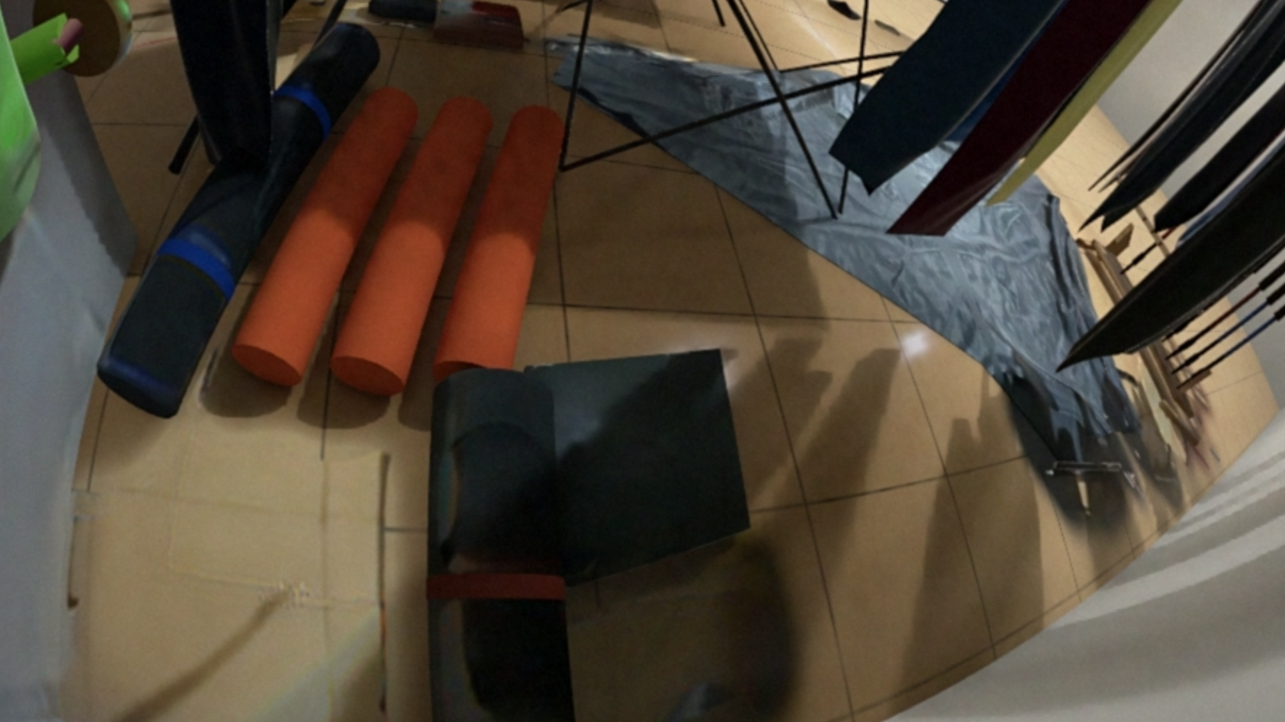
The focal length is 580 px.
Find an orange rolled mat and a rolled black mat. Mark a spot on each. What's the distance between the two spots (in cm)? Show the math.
Orange rolled mat: at (473, 306), depth ≈ 63.4 cm
Rolled black mat: at (502, 654), depth ≈ 40.0 cm
Gap in the image plane ≈ 29.0 cm
Depth gap = 63.4 - 40.0 = 23.4 cm
Straight-line distance = √(gap in the image plane² + depth gap²) = √(29.0² + 23.4²) = 37.3 cm
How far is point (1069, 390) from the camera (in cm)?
105.2
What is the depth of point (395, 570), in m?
0.516
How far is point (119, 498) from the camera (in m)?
0.426
